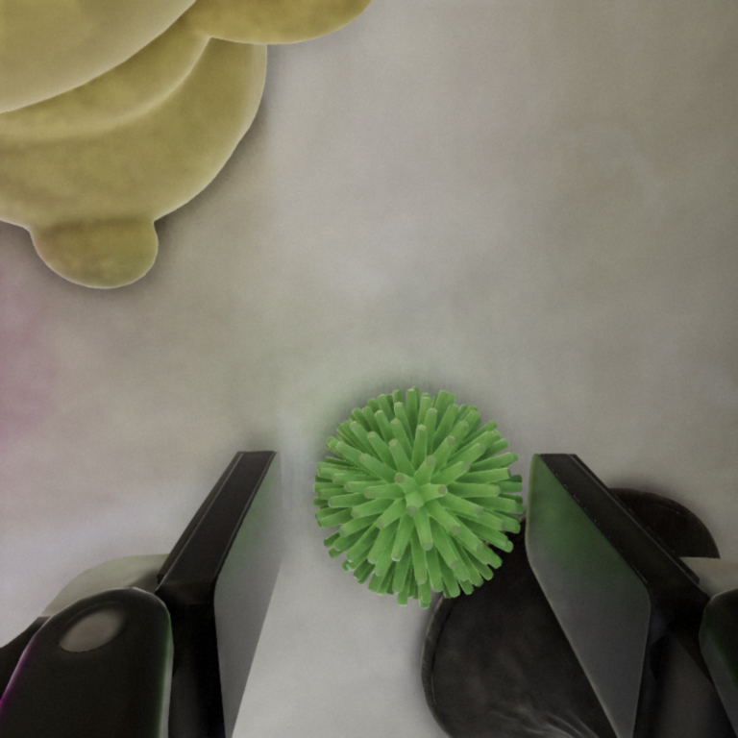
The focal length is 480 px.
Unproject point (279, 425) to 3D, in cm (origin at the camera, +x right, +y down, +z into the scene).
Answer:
(-1.9, 1.2, 10.3)

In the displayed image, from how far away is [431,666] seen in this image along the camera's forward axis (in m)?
0.127

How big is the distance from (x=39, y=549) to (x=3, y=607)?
16 mm

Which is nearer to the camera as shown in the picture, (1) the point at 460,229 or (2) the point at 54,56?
(2) the point at 54,56

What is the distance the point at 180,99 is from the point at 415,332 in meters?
0.063

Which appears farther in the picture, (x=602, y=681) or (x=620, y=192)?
(x=620, y=192)

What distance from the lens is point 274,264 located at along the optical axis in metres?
0.093

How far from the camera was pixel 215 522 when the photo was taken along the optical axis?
0.061 metres

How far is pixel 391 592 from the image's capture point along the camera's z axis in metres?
0.088

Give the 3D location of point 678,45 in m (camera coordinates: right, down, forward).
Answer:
(0.064, -0.067, 0.098)

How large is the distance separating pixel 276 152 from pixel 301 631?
11.1 centimetres

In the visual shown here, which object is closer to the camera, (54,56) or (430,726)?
(54,56)

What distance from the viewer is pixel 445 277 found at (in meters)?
0.101

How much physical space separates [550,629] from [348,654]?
0.052 metres

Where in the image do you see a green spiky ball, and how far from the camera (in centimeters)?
[402,477], 7.4 centimeters

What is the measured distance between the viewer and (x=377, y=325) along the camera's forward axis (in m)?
0.101

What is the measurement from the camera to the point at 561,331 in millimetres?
111

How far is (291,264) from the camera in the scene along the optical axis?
0.094 m
